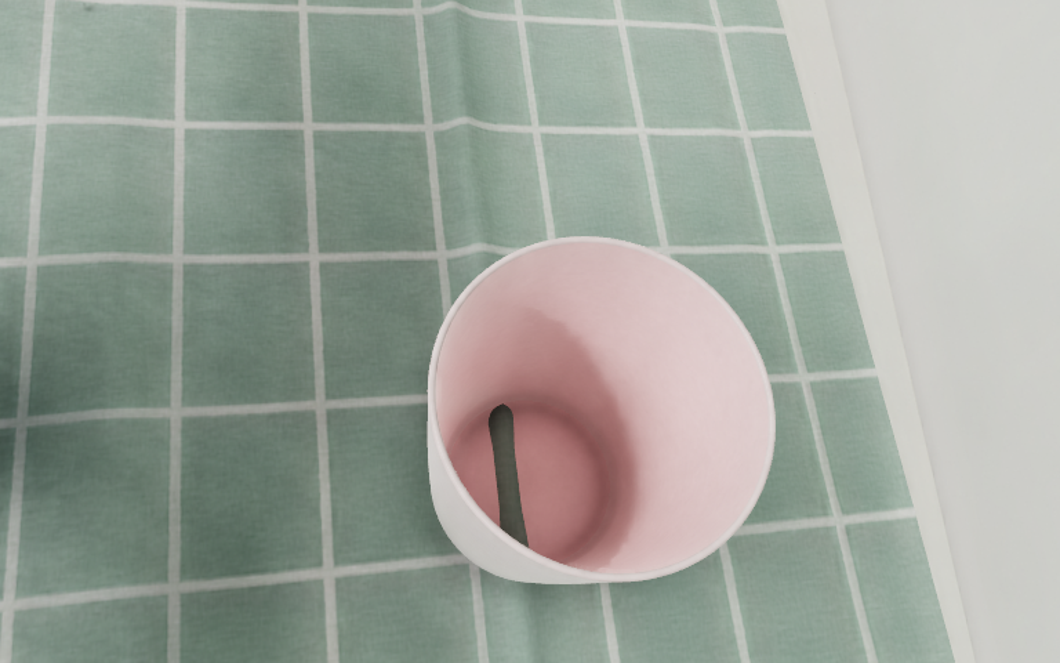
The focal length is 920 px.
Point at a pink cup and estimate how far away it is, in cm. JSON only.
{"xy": [635, 409], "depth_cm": 25.4}
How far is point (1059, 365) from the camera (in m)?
0.251
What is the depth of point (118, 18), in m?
0.297
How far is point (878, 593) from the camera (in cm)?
28.0
